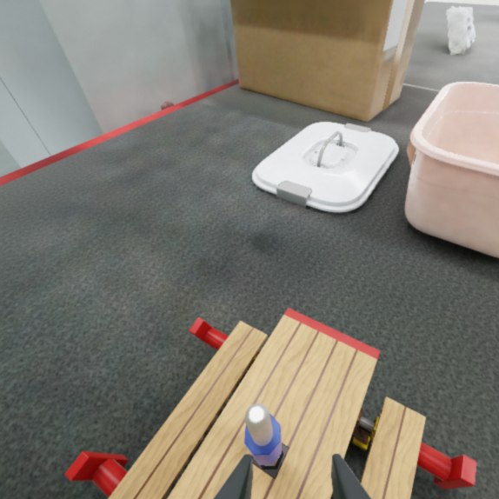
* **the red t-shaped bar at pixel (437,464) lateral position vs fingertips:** right 104 mm
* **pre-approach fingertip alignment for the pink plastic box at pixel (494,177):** right 228 mm / up 90 mm
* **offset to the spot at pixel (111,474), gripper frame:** left 127 mm / down 106 mm / forward 75 mm
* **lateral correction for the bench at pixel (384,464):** right
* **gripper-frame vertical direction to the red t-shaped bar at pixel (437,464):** down
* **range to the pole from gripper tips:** 21 mm
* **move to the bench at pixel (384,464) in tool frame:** right 65 mm / down 97 mm / forward 74 mm
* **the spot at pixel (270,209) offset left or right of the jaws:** left 35 mm
